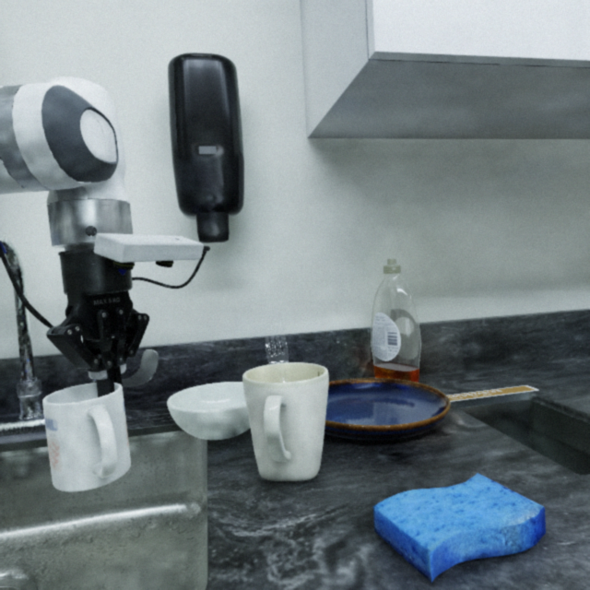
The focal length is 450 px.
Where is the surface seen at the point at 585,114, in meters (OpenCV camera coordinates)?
(0.499, -0.309, 0.772)

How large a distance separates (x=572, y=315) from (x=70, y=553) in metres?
0.988

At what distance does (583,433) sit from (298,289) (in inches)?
19.43

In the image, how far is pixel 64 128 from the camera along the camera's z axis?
0.395 metres

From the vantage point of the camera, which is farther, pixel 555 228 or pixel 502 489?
pixel 555 228

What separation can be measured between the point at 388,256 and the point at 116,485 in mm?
604

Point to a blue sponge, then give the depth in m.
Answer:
(495, 530), 0.332 m

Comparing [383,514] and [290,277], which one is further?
[290,277]

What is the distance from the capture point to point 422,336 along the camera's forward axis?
0.874 meters

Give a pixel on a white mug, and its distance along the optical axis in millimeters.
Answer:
(85, 452), 469 millimeters

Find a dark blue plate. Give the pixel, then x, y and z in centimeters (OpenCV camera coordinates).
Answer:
(355,418), at (8.3, 17.0, 61.7)

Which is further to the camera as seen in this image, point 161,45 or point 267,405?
point 161,45

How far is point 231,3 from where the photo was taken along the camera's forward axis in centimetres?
78.6

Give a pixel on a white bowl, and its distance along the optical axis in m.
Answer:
(198,406), 0.663 m

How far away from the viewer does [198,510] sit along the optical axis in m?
0.659

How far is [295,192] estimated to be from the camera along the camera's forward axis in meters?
0.827

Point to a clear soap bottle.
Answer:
(388, 323)

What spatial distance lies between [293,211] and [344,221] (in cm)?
9.9

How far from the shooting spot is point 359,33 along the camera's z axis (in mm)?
535

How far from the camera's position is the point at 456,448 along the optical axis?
0.531m

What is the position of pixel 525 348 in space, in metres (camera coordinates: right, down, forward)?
(0.471, 0.109, 0.921)

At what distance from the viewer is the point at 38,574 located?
567mm

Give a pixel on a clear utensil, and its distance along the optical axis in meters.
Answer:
(277, 361), 0.533 meters
